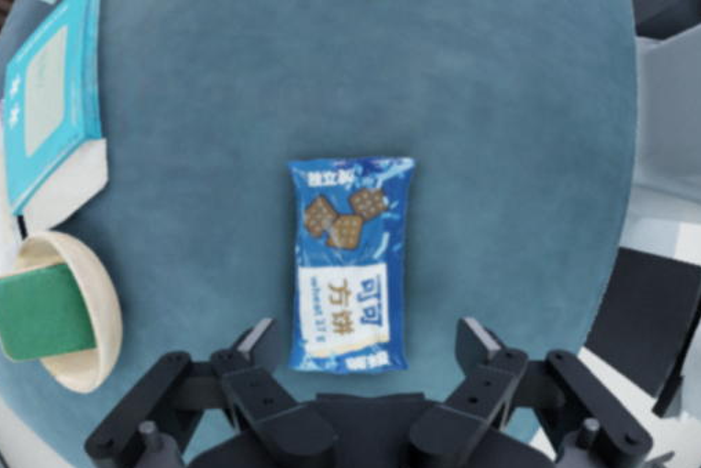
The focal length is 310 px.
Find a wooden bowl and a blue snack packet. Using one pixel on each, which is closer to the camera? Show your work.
Wooden bowl: pixel (55, 245), depth ≈ 12.3 cm
Blue snack packet: pixel (359, 207), depth ≈ 14.7 cm
Compare the depths: 12.3 < 14.7
Closer: wooden bowl
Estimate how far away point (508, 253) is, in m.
0.166
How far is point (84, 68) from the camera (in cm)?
13.2
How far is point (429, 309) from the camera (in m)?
0.170
